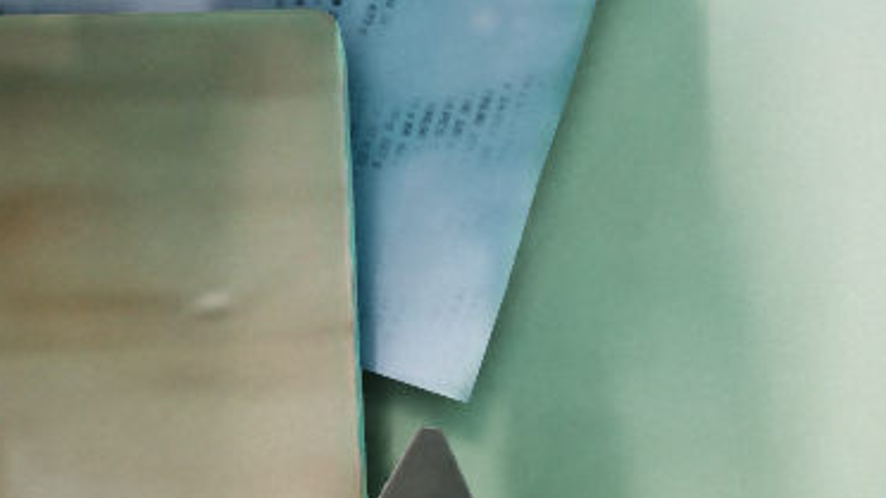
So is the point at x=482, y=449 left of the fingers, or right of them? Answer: right
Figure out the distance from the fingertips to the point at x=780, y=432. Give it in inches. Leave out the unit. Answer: 3.7
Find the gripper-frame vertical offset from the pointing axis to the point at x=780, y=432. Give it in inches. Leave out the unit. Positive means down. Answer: 0.7
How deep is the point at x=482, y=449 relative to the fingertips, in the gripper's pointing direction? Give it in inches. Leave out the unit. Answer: 0.8
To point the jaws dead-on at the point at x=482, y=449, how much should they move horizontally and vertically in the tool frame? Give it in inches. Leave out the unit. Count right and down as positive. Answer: 0.5, 0.8
